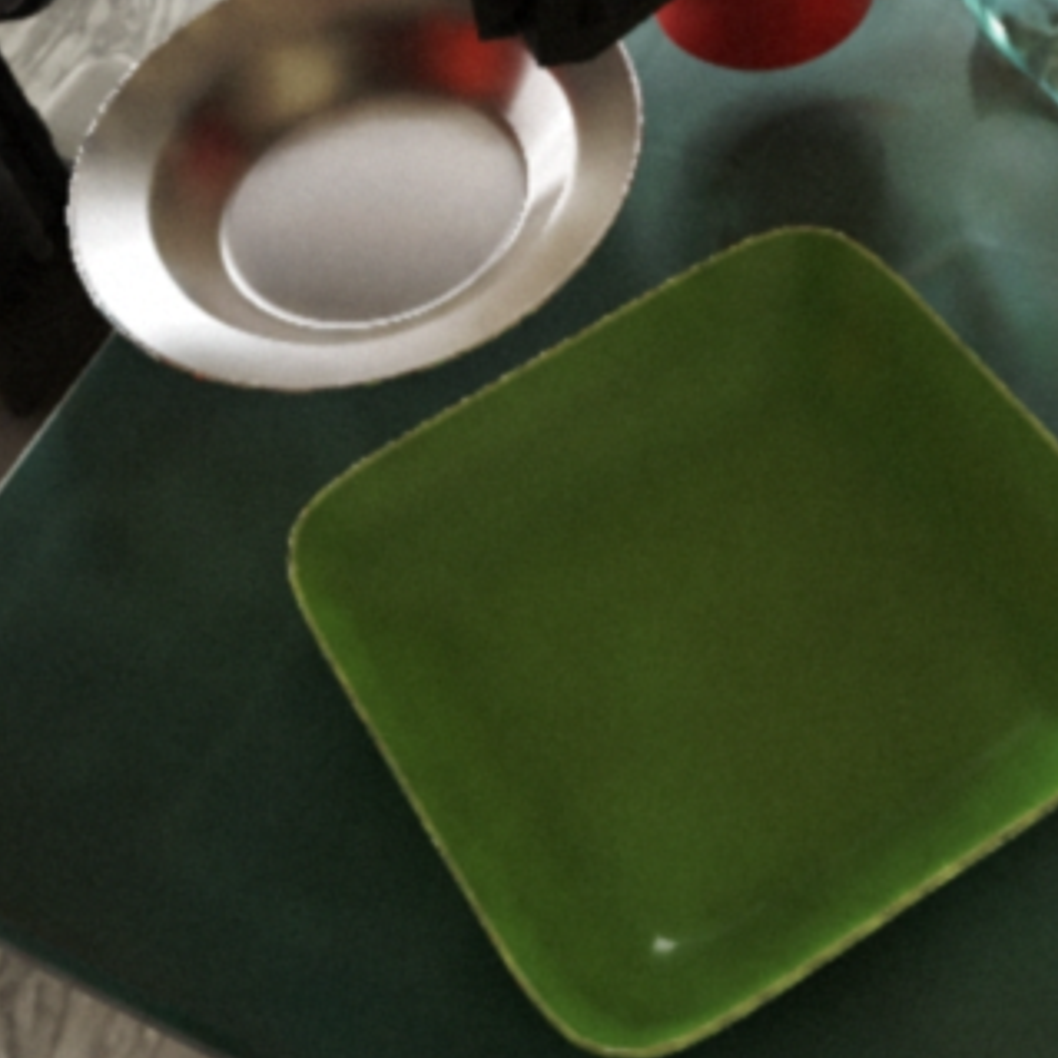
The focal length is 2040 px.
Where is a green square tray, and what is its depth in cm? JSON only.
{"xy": [827, 625], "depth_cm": 61.1}
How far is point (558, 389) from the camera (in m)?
0.647
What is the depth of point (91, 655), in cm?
65.2
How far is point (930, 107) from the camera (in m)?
0.732
